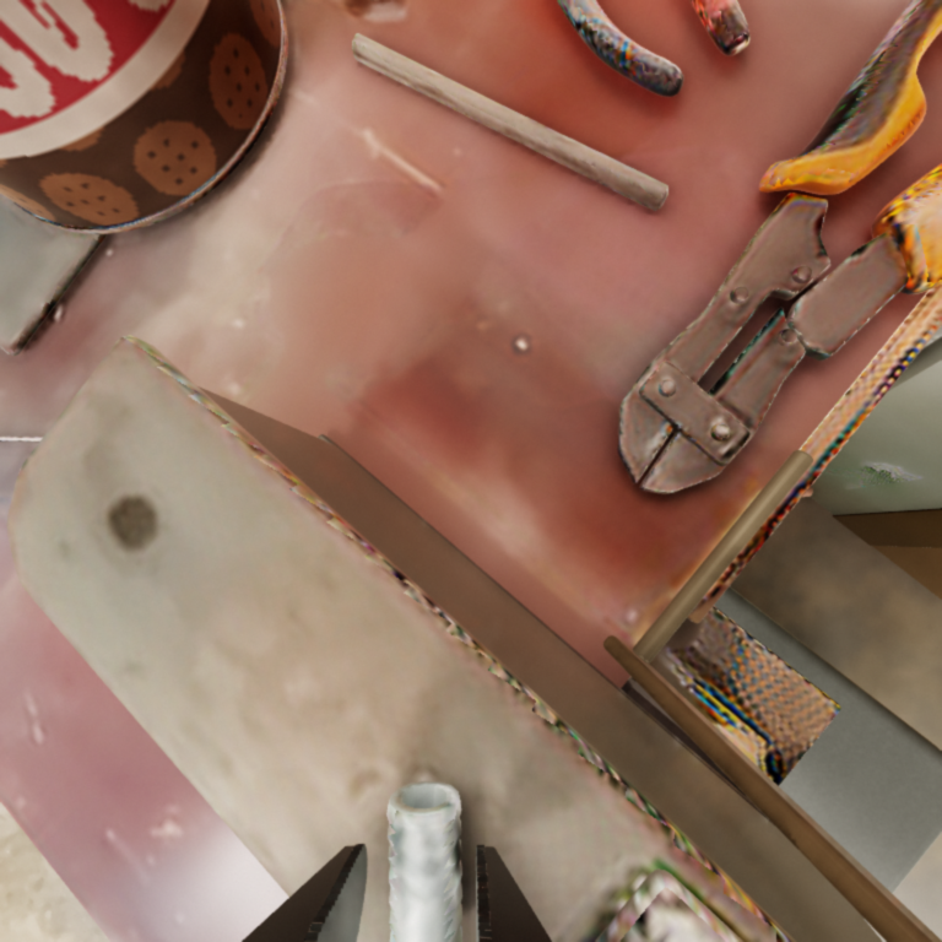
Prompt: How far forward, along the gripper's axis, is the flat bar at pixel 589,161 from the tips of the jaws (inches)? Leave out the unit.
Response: 4

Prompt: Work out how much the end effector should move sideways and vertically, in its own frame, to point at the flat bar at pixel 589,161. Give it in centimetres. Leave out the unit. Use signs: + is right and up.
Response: [+5, +17]

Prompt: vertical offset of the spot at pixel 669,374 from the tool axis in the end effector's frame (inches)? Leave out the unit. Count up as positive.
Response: +4

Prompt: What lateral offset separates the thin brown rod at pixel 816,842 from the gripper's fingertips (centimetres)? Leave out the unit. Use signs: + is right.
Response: +5

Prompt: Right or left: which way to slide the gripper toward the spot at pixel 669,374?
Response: right

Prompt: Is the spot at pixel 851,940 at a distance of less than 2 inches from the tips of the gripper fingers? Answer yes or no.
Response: No.

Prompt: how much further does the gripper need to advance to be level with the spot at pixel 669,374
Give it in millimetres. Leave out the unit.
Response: 85

